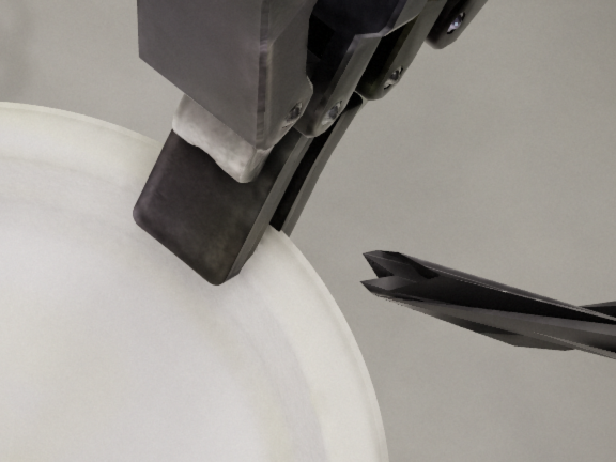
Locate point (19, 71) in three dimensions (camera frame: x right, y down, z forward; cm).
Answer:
(-7.9, -4.4, 84.3)

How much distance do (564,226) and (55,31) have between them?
154mm

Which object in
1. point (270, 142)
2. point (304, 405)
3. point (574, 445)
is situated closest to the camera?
point (270, 142)

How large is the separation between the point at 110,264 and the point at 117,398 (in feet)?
0.08

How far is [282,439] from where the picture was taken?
0.55 meters

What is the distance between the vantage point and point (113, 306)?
56.0cm

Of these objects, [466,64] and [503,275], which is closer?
[503,275]

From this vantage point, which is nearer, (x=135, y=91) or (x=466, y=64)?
(x=135, y=91)

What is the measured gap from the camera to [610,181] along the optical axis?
0.90 metres

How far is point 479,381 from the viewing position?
81.7cm

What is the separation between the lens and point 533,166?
0.90 metres

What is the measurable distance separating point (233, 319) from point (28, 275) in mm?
39

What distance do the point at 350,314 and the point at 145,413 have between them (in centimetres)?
26.9

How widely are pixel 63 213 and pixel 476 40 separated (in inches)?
15.08

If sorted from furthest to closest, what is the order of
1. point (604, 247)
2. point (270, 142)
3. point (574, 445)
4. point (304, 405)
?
point (604, 247) > point (574, 445) > point (304, 405) > point (270, 142)

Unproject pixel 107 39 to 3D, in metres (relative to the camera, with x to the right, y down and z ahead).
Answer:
(-0.056, -0.054, 0.867)

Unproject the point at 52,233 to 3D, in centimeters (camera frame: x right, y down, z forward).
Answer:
(-4.7, 0.0, 56.5)

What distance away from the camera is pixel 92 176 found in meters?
0.56

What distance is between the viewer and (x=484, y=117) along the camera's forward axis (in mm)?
904

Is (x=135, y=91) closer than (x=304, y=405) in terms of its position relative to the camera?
No

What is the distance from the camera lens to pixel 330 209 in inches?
33.36

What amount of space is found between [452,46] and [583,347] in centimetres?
61.3

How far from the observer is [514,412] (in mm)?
814
